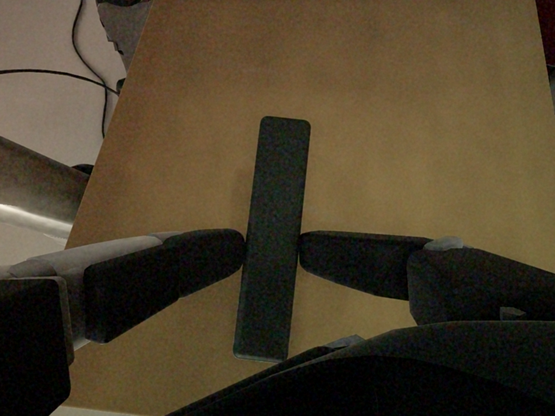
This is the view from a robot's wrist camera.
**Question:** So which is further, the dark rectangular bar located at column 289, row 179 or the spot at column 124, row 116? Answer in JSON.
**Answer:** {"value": "spot at column 124, row 116"}

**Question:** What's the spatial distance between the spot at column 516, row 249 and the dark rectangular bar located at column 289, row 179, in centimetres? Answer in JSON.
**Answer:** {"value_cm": 17.3}

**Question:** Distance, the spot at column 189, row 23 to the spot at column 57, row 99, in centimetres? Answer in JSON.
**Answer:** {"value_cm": 74.0}

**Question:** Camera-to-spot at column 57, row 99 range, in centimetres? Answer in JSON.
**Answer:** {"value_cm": 67.0}

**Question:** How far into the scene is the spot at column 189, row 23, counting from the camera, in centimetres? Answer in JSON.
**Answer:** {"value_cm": 18.7}

